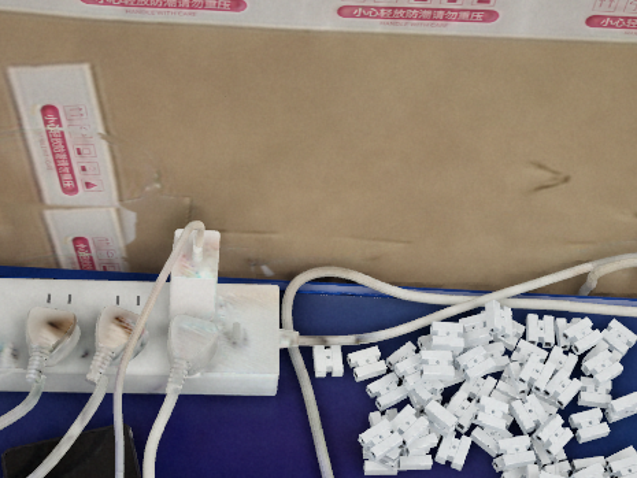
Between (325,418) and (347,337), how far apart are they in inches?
2.13

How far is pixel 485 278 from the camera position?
0.996m

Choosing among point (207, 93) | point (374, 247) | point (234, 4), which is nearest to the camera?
point (234, 4)

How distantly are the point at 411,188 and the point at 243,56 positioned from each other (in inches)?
6.38

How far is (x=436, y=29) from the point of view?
0.787 m

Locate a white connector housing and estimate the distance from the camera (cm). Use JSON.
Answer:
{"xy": [365, 356], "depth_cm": 93.9}

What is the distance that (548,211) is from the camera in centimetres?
93.4

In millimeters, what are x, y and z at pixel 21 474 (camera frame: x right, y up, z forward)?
(-175, -139, 869)

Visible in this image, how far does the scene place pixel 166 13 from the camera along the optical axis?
2.530 ft

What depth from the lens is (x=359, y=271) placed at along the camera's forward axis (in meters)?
0.987

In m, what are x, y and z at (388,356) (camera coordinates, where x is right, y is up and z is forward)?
(0.045, -0.076, 0.950)

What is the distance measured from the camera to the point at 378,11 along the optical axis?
30.43 inches

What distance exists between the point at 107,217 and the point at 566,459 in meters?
0.327

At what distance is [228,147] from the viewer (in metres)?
0.869

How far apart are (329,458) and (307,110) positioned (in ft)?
0.719

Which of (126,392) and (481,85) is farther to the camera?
(126,392)

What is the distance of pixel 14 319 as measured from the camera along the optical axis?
2.975 feet

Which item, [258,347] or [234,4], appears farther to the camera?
[258,347]
